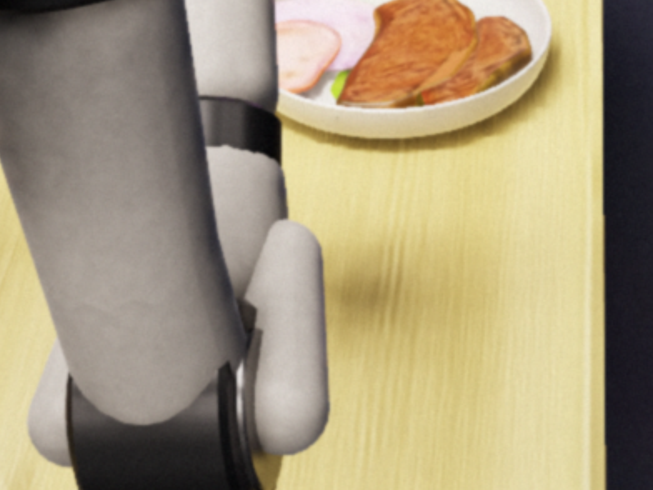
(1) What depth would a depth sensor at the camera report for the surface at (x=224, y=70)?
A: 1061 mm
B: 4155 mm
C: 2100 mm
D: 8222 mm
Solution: A: 1061 mm
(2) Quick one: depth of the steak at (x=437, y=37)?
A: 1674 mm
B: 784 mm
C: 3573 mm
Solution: A: 1674 mm
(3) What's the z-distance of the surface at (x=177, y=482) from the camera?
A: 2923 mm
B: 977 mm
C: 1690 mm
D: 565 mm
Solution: B: 977 mm
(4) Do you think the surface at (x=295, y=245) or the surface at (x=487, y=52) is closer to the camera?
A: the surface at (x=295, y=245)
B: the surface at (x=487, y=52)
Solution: A: the surface at (x=295, y=245)
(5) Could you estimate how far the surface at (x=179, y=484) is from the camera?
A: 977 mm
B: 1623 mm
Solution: A: 977 mm
